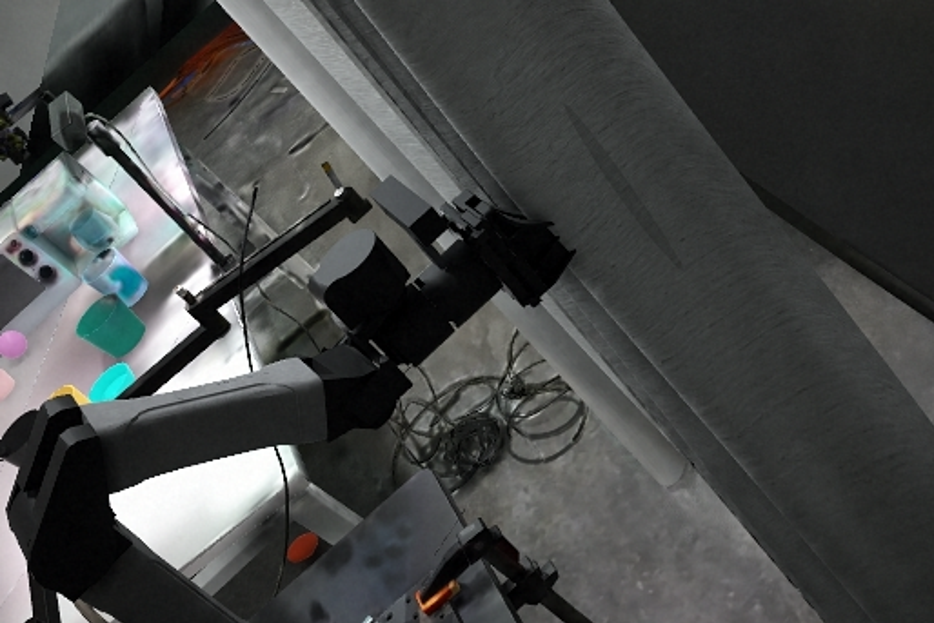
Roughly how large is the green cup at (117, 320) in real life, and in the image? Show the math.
Actual size ≈ 10.4 cm
Endpoints: (94, 344), (130, 308)
Apparent size = sqrt((130 - 94)^2 + (344 - 308)^2) = 51 px
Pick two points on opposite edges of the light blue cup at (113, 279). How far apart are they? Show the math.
Actual size ≈ 14.1 cm
Endpoints: (93, 259), (136, 302)
Apparent size = sqrt((136 - 93)^2 + (302 - 259)^2) = 61 px
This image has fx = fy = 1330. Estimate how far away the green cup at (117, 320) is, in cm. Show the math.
Distance = focal length * actual size / apparent size = 1330 * 10.4 / 51 = 271.2 cm
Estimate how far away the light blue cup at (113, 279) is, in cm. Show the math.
Distance = focal length * actual size / apparent size = 1330 * 14.1 / 61 = 307.4 cm
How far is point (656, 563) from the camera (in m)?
2.661
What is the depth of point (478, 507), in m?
3.066
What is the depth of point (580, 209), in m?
1.157
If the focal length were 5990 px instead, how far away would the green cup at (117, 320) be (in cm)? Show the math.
Distance = focal length * actual size / apparent size = 5990 * 10.4 / 51 = 1221.5 cm
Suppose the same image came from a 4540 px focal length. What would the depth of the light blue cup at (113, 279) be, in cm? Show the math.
Distance = focal length * actual size / apparent size = 4540 * 14.1 / 61 = 1049.4 cm
